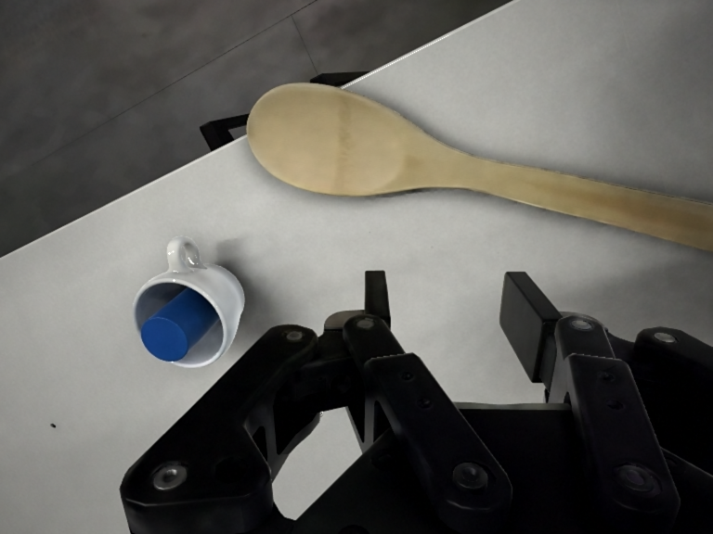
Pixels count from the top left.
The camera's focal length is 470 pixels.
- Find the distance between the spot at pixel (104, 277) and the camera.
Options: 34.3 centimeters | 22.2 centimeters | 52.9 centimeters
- 34.3 centimeters
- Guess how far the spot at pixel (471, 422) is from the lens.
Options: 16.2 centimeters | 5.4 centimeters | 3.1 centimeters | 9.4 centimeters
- 9.4 centimeters
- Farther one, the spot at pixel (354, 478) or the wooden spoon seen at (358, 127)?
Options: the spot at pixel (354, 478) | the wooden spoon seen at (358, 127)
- the wooden spoon seen at (358, 127)
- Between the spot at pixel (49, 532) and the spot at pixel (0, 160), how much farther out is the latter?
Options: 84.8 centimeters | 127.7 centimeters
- 84.8 centimeters
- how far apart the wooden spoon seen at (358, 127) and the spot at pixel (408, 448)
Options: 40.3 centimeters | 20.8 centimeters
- 20.8 centimeters
